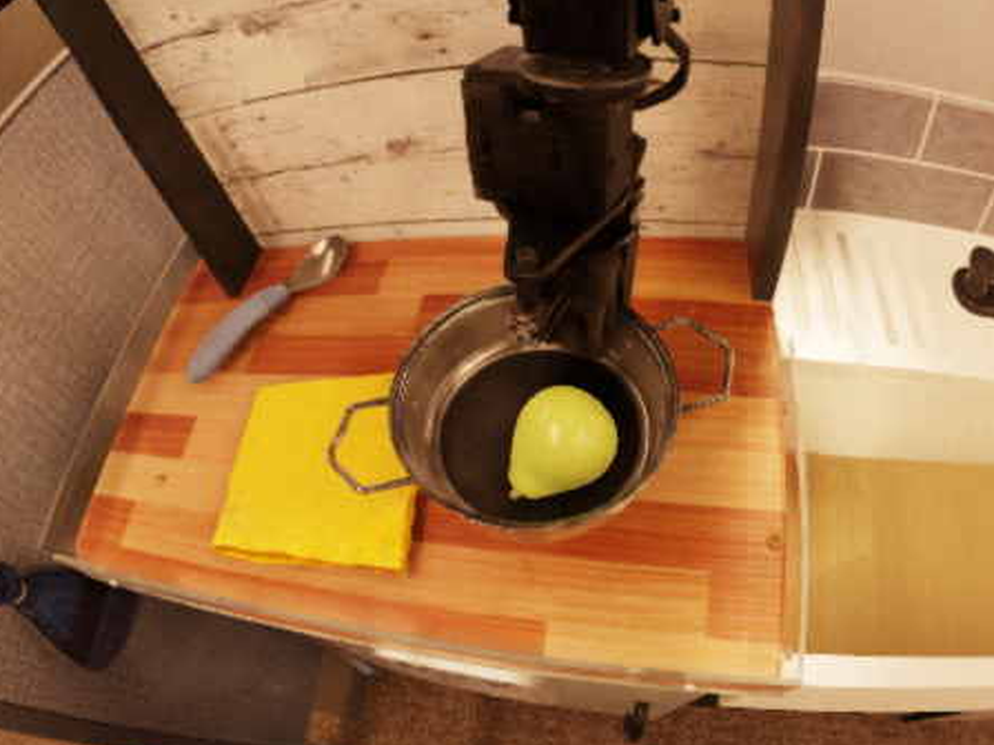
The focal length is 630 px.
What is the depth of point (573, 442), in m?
0.19
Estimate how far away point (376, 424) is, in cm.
31.9
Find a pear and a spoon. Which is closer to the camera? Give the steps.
Pear: at (553, 464), depth: about 19.6 cm
Spoon: at (313, 264), depth: about 39.3 cm
Comparison: 19.6 < 39.3
Closer: pear
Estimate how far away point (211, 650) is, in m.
0.51
